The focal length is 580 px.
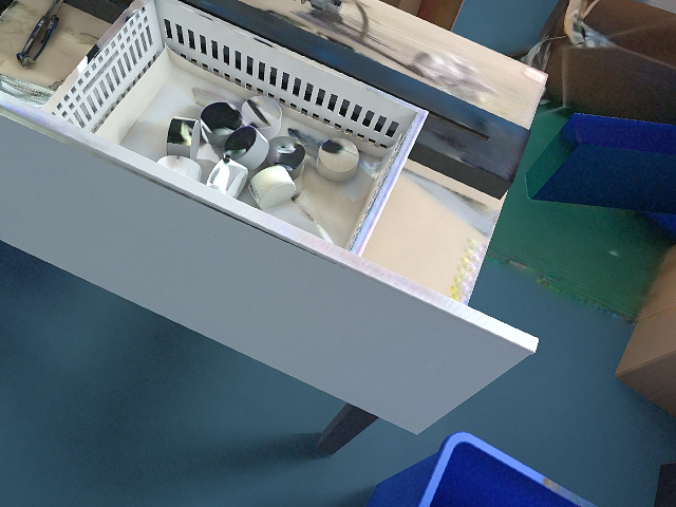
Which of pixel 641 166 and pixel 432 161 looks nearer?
pixel 432 161

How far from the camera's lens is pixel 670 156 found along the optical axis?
1443mm

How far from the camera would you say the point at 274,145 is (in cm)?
76.3

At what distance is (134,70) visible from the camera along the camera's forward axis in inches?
30.20

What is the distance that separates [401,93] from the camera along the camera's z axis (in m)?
0.818

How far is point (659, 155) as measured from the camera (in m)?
1.441

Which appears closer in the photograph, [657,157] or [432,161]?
[432,161]

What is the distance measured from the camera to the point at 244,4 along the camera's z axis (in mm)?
845

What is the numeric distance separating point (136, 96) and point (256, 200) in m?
0.219

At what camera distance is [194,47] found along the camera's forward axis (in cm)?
81.5

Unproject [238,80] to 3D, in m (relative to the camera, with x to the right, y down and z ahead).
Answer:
(-0.143, -0.247, 0.837)

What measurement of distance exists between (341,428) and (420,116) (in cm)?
55.4

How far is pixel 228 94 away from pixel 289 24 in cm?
13.8

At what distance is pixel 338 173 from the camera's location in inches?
30.16

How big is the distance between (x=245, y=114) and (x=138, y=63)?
0.154m

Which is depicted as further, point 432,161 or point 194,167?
point 432,161

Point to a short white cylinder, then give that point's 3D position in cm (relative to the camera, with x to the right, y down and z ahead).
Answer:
[285,156], at (-6.8, -12.5, 75.8)

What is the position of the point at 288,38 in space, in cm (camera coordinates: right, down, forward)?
(-7.0, -30.5, 83.1)
